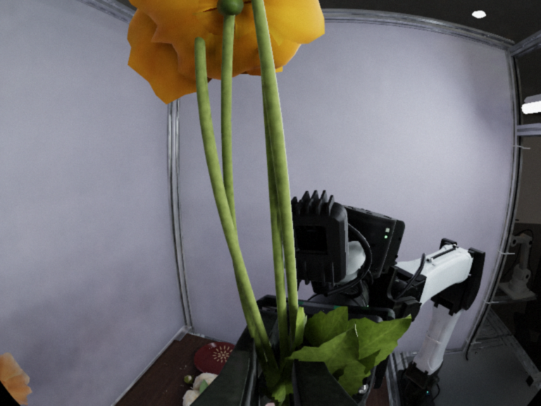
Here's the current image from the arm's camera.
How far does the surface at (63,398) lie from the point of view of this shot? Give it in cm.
I'd estimate 30.4 centimetres.
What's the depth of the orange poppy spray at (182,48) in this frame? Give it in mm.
Roughly 61 millimetres.
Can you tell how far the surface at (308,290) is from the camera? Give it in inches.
It's about 28.5 inches away.
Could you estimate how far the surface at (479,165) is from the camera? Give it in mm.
About 533 millimetres.
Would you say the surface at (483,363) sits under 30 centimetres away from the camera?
no
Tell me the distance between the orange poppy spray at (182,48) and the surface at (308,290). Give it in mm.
Approximately 743 millimetres.
